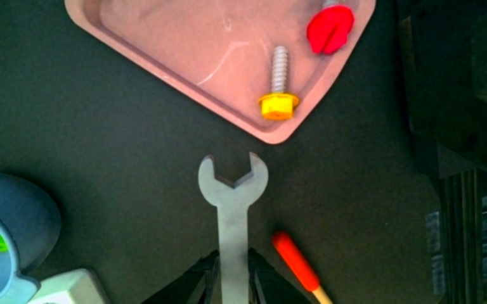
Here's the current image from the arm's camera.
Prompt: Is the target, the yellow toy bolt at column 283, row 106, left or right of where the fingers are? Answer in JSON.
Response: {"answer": "right"}

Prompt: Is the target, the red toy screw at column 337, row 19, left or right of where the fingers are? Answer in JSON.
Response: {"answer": "right"}

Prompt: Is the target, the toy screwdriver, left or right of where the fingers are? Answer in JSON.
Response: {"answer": "right"}

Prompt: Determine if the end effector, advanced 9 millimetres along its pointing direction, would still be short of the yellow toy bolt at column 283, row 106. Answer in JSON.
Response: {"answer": true}

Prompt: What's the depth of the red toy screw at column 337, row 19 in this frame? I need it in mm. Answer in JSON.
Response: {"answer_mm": 115}

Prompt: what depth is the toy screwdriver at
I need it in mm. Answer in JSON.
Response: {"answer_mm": 175}

